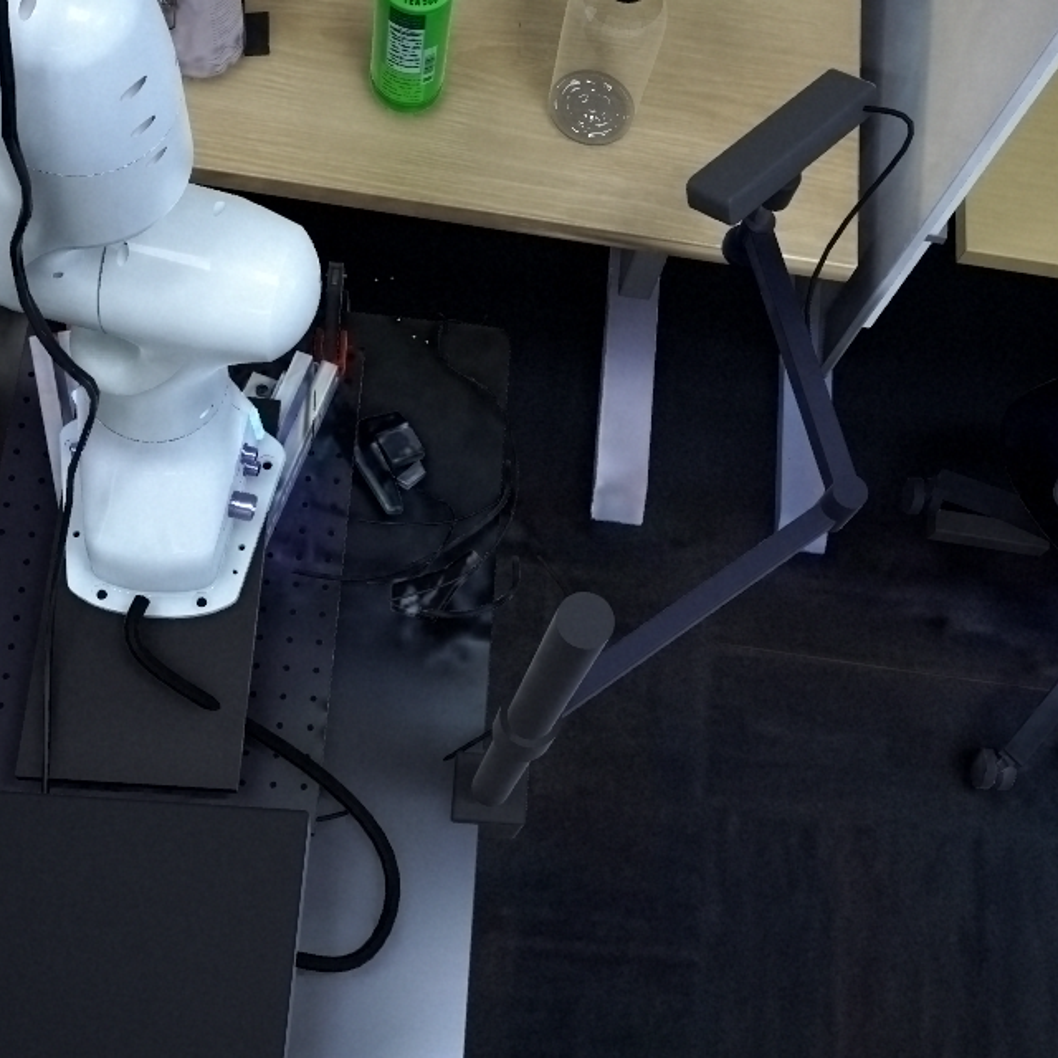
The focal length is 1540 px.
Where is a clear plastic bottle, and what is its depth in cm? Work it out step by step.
Location: (614, 85)
Edges: (555, 59), (649, 77)
Apparent span = √((649 − 555)² + (77 − 59)²) = 96 px
True span ≈ 8.6 cm
Depth = focal length × true span ÷ apparent span = 1540 × 8.6 ÷ 96 = 138.0 cm
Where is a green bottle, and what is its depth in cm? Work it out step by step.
Location: (417, 58)
Edges: (372, 53), (446, 58)
Apparent span = √((446 − 372)² + (58 − 53)²) = 74 px
True span ≈ 6.6 cm
Depth = focal length × true span ÷ apparent span = 1540 × 6.6 ÷ 74 = 137.4 cm
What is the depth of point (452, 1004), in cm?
126.2
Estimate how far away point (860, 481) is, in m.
1.159
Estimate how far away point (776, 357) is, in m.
2.371
